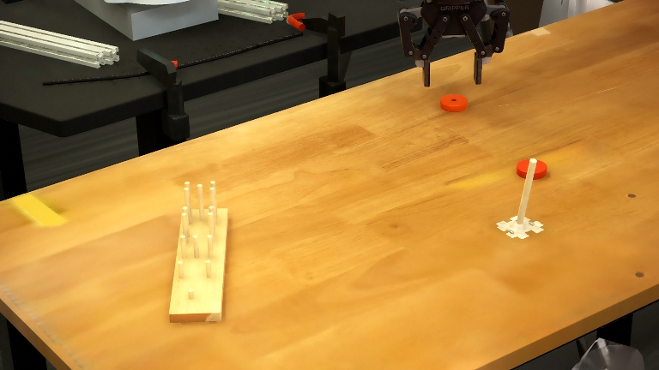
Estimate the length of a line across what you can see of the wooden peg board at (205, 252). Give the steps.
True size ≈ 5.4 cm
Opposite edges: (176, 250), (225, 254)
Apparent size = sqrt((225 - 176)^2 + (254 - 250)^2) = 49 px
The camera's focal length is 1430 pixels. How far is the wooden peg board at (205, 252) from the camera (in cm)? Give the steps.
Distance from the camera = focal length * true size / apparent size = 1430 * 5.4 / 49 = 157.6 cm
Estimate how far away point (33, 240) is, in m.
1.593
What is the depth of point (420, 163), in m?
1.739
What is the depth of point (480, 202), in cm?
164.9
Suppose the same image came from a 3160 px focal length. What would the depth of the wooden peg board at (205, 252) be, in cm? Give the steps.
Distance from the camera = focal length * true size / apparent size = 3160 * 5.4 / 49 = 348.2 cm
